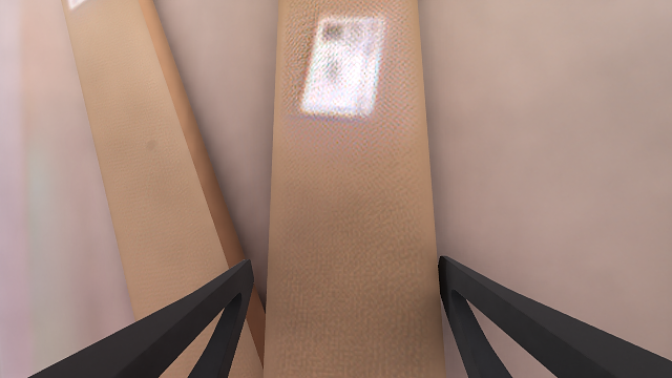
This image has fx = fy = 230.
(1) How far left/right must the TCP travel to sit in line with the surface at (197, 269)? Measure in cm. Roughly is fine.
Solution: left: 9
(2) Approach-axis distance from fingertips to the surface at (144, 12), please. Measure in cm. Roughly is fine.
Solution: 15
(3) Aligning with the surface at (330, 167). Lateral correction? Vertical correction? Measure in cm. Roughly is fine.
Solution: left: 1, then up: 4
